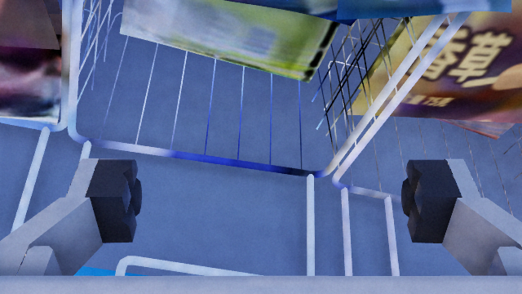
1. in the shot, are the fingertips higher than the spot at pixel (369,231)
Yes
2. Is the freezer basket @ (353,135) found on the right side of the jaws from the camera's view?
Yes
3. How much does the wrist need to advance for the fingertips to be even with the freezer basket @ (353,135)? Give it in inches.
6.4 inches
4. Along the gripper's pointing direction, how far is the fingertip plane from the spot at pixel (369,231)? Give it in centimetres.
15.9 centimetres
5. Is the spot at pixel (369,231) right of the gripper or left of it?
Right
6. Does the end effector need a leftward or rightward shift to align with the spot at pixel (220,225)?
Left
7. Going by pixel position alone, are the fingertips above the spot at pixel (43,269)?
Yes
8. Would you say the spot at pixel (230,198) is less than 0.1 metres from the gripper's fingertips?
No
